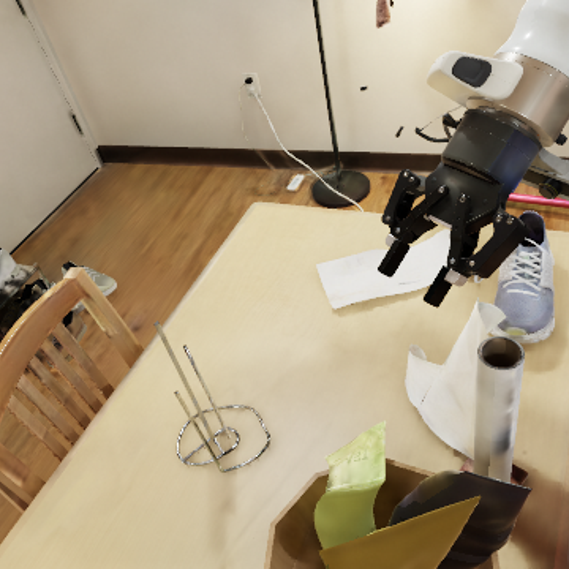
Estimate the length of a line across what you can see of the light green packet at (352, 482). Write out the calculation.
True span ~ 5.6 cm
Edges: (328, 479), (378, 487)
Span in pixels = sqrt((378 - 328)**2 + (487 - 479)**2) = 51 px
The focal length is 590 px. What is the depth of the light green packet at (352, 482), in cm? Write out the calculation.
Depth = focal length * true span / span in pixels = 590 * 5.6 / 51 = 64.8 cm
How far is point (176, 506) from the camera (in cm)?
86.7
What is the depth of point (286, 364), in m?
1.025
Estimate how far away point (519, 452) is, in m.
0.821
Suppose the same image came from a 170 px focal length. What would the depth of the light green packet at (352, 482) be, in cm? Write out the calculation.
Depth = focal length * true span / span in pixels = 170 * 5.6 / 51 = 18.7 cm
